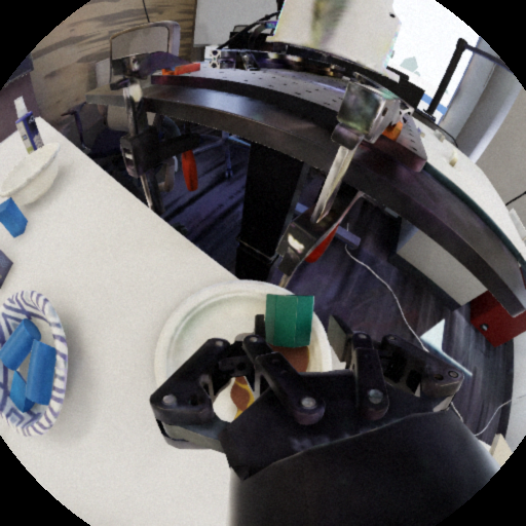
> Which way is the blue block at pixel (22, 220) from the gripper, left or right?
left
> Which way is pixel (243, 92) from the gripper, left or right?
left
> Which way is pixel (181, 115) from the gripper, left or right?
left
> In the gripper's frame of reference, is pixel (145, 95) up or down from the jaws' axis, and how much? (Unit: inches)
8.5 inches up
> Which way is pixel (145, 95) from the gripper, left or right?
left
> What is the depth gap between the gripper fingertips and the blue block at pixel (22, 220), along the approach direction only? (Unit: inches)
2.0 inches
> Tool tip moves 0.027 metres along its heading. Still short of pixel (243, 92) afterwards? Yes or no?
no
